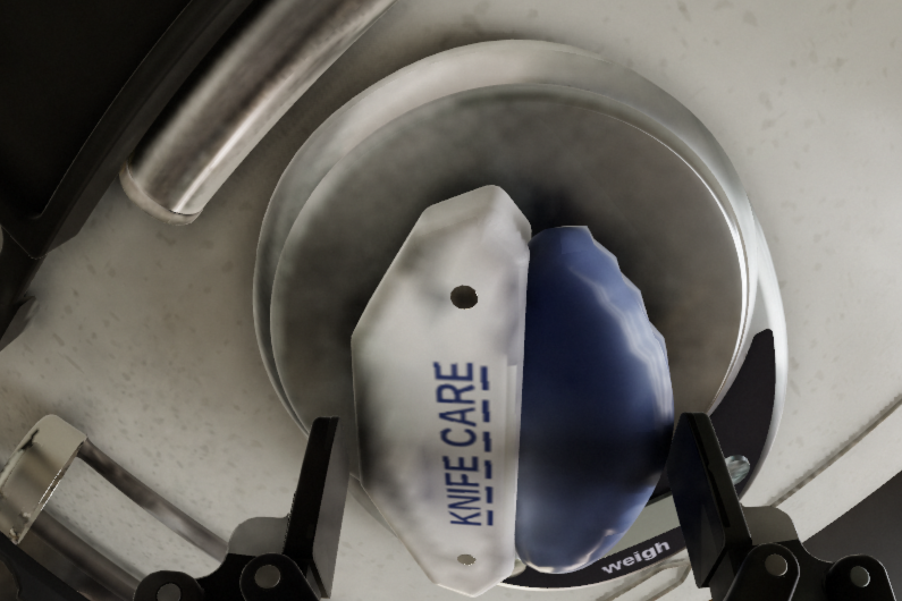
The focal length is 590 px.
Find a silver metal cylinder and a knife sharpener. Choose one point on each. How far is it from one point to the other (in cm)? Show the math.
Silver metal cylinder: at (330, 19), depth ≈ 12.1 cm
Knife sharpener: at (514, 430), depth ≈ 12.9 cm
Gap across the image ≈ 10.4 cm
Depth gap = 12.9 - 12.1 = 0.8 cm
Distance = √(gap across the image² + depth gap²) = √(10.4² + 0.8²) = 10.4 cm
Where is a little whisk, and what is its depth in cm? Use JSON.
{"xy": [810, 479], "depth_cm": 22.1}
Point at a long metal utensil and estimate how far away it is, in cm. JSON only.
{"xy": [11, 505], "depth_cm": 16.1}
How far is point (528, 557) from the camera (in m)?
0.158
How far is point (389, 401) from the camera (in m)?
0.128
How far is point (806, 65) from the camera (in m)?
0.147
